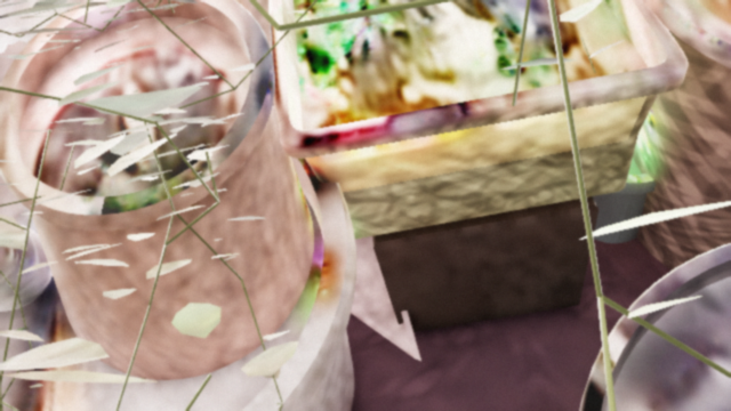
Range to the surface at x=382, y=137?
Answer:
Approximately 41.6 centimetres.
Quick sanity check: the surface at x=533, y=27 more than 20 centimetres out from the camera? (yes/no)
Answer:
Yes.
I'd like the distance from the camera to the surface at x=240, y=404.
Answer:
Approximately 44.6 centimetres.
